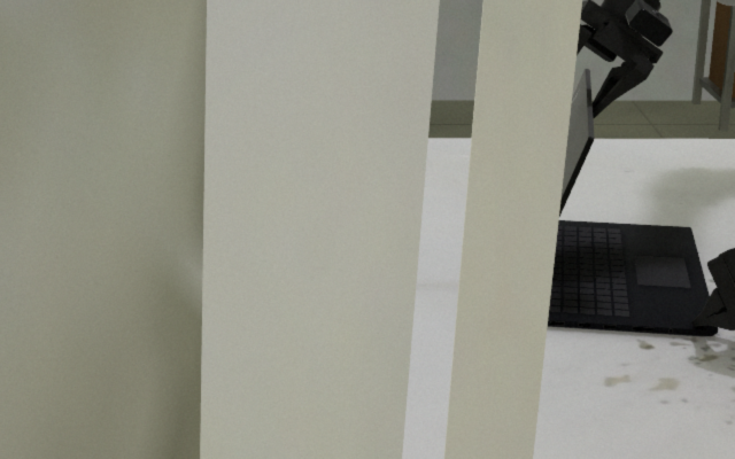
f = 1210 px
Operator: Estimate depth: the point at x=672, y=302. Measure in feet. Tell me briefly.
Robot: I'd estimate 4.3 ft.
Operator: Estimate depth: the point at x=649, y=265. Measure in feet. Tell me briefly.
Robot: I'd estimate 4.6 ft.
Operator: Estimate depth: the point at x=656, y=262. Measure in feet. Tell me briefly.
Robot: I'd estimate 4.7 ft.
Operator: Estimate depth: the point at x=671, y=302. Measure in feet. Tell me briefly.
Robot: I'd estimate 4.3 ft.
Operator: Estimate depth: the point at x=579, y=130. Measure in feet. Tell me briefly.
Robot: I'd estimate 4.2 ft.
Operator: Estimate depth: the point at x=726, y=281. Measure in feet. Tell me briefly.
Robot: I'd estimate 3.9 ft.
